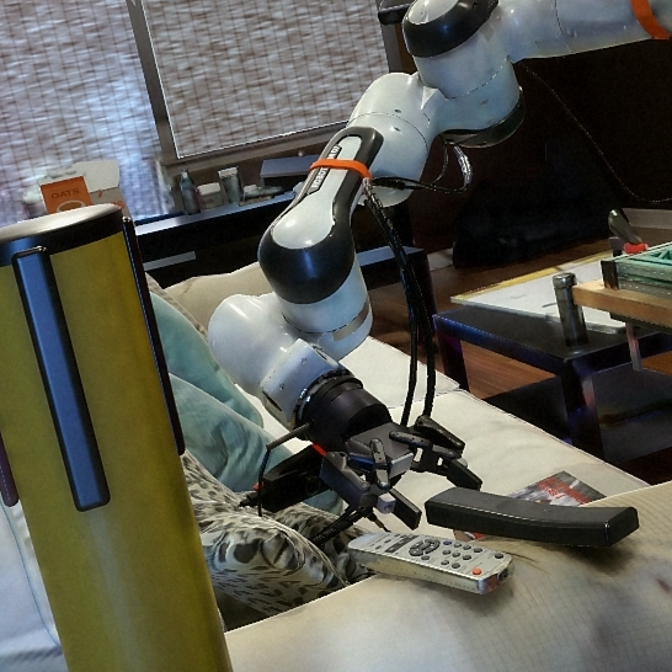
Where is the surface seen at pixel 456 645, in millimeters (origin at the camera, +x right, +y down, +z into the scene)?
(91, 234, 755)

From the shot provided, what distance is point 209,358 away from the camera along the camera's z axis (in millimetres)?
1827

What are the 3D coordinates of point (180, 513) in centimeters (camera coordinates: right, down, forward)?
(-6.2, 7.0, 39.2)

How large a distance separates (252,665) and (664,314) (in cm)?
74.3

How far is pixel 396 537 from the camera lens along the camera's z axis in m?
0.86

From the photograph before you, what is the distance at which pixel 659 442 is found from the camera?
2.38m

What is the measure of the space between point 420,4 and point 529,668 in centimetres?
79.0

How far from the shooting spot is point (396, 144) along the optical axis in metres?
1.16

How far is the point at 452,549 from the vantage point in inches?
31.76

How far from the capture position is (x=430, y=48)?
1.19 meters

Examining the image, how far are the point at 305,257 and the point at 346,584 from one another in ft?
1.05

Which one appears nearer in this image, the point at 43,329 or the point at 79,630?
the point at 43,329

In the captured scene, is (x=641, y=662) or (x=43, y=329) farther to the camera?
(x=641, y=662)

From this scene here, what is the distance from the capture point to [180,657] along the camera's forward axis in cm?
39.0

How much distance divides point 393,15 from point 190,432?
75.1 centimetres

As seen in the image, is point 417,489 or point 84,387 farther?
point 417,489

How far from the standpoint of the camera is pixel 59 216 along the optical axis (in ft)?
1.24
